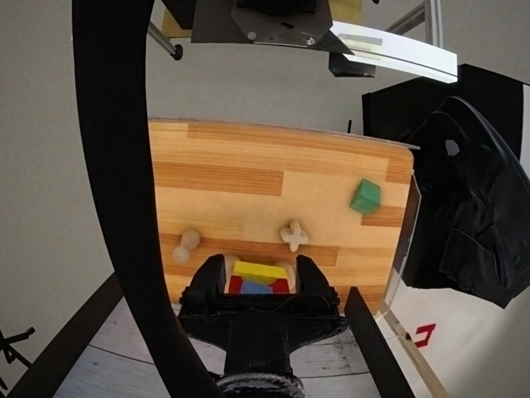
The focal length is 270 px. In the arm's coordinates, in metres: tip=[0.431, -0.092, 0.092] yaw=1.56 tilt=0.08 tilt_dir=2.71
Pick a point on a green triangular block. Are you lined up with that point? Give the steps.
Green triangular block: at (361, 200)
Where the gripper would land: (258, 217)
Offset right in the image ~ 0.124 m
Offset up in the image ~ 0.024 m
Image right, in the arm's axes = (cos(yaw), sin(yaw)) = (cos(1.56), sin(1.56)) = (0.011, 1.000)
Image up, in the arm's axes = (-sin(yaw), cos(yaw)) = (-1.000, 0.011)
Move = offset right * image right + offset up * image up = 0.124 * (0.011, 1.000) + 0.024 * (-1.000, 0.011) = (-0.023, 0.124) m
New position = tip + move = (0.431, -0.092) + (-0.023, 0.124) = (0.408, 0.032) m
Distance to move = sqrt((-0.023)**2 + 0.124**2) = 0.126 m
Lined up (within 0.02 m)? 0.126 >= 0.02, so no
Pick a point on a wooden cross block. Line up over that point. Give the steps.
Wooden cross block: at (288, 235)
Where the gripper would land: (258, 217)
Offset right in the image ~ 0.034 m
Offset up in the image ~ -0.013 m
Image right, in the arm's axes = (cos(yaw), sin(yaw)) = (cos(1.56), sin(1.56)) = (0.011, 1.000)
Image up, in the arm's axes = (-sin(yaw), cos(yaw)) = (-1.000, 0.011)
Move = offset right * image right + offset up * image up = 0.034 * (0.011, 1.000) + (-0.013) * (-1.000, 0.011) = (0.013, 0.034) m
New position = tip + move = (0.431, -0.092) + (0.013, 0.034) = (0.444, -0.058) m
Distance to move = sqrt(0.013**2 + 0.034**2) = 0.036 m
Lined up before moving (within 0.02 m)? 0.036 >= 0.02, so no
